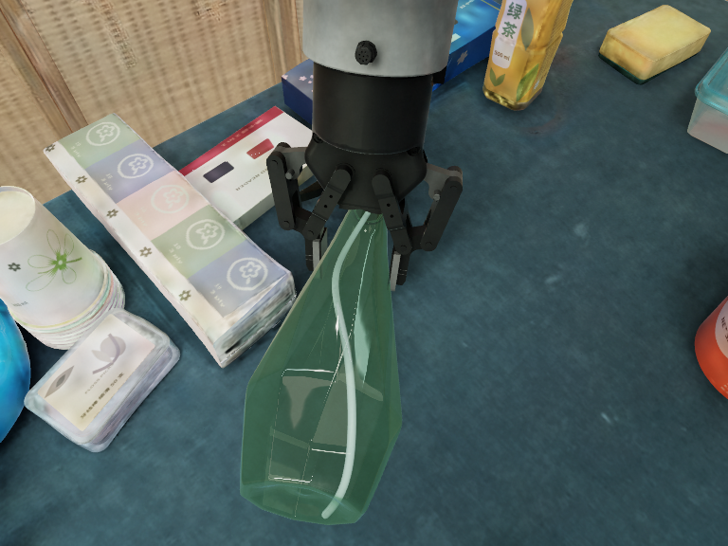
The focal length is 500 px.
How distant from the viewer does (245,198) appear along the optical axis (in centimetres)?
45.9

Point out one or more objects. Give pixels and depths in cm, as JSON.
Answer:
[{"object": "green spray bottle", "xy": [318, 442], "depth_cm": 25.9}, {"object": "clear plastic food box", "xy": [710, 122], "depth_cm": 50.5}, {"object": "yellow tea bottle", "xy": [525, 49], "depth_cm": 49.4}, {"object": "yellow sponge", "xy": [646, 52], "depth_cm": 56.1}]

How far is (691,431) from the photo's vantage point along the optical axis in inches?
14.45

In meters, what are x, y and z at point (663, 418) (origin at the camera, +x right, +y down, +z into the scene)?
(0.222, 0.108, 0.372)

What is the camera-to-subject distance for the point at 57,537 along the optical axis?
1.073 ft

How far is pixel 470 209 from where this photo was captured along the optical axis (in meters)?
0.479

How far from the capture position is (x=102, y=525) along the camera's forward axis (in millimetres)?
331

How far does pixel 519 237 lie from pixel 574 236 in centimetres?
5.1

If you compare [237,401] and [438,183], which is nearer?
[438,183]

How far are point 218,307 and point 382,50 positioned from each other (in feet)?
0.683

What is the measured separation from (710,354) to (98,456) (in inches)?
17.96

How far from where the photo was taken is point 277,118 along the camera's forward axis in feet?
1.698

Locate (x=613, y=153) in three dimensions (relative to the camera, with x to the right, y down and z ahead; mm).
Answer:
(260, -125, 521)

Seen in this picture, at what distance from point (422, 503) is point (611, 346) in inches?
7.78

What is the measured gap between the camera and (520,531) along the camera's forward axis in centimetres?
33.1

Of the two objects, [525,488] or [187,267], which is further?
[187,267]

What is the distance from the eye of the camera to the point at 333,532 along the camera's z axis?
12.99 inches

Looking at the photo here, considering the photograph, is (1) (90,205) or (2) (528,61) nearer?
(1) (90,205)
